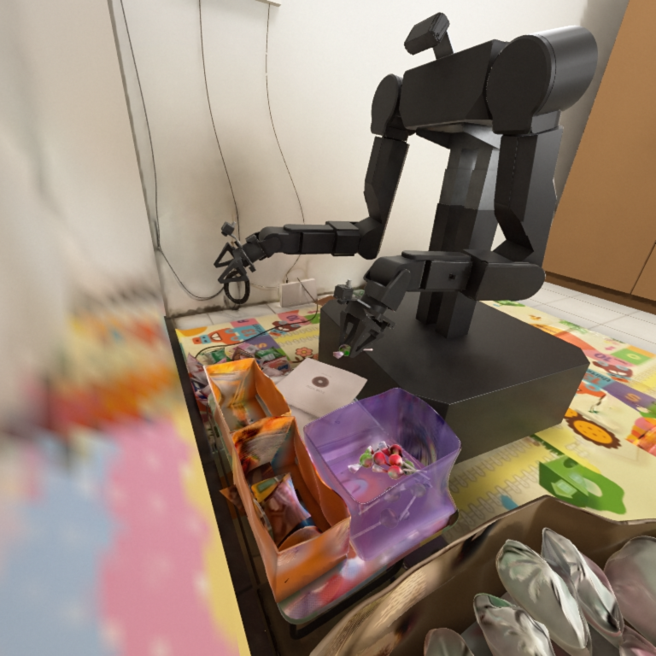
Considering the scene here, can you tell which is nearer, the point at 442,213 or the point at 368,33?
the point at 442,213

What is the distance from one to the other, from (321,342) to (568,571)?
0.819 m

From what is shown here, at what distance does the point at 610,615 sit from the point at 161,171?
161.8cm

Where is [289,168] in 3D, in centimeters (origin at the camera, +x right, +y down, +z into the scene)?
(-17.8, -73.0, 148.9)

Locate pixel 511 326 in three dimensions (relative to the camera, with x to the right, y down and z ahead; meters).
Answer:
(0.581, -0.004, 1.030)

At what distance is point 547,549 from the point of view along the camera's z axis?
453 millimetres

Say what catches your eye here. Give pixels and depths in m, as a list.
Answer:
- purple tray [389,518]: 0.430 m
- silvery packet [609,625]: 0.372 m
- orange display box [242,412]: 0.677 m

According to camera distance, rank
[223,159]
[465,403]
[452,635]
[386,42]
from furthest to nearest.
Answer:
1. [386,42]
2. [223,159]
3. [465,403]
4. [452,635]

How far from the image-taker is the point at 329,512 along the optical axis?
0.442m

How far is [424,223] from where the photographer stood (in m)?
2.020

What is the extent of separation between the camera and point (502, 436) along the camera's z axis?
0.829 metres

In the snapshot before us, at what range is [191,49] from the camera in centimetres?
115.6

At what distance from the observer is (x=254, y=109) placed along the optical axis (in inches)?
52.24

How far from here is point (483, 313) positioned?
3.675 ft

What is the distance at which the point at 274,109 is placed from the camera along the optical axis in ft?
4.465

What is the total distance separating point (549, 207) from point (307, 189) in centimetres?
116.2

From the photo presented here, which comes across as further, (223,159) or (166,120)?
(223,159)

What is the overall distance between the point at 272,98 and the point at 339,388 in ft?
4.152
